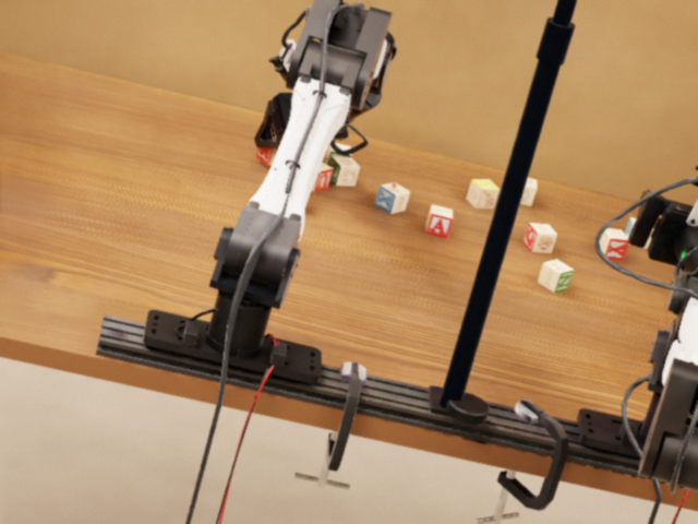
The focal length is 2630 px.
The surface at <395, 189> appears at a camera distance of 3.43 meters.
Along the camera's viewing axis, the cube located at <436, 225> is 3.40 meters out.
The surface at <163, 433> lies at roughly 4.28 meters from the camera.
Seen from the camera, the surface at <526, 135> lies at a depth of 2.79 meters.
